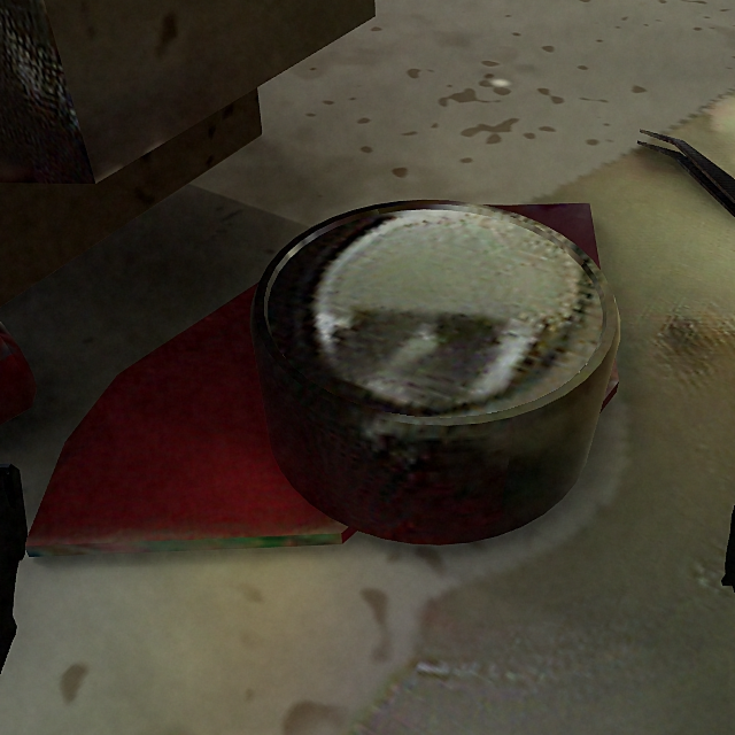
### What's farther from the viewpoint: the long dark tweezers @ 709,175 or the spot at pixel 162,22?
The long dark tweezers @ 709,175.

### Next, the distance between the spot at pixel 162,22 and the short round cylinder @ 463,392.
3.1 inches.

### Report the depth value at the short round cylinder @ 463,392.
4.8 inches.

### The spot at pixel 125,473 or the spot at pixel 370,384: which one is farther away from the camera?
The spot at pixel 125,473.

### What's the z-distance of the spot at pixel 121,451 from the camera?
5.9 inches.

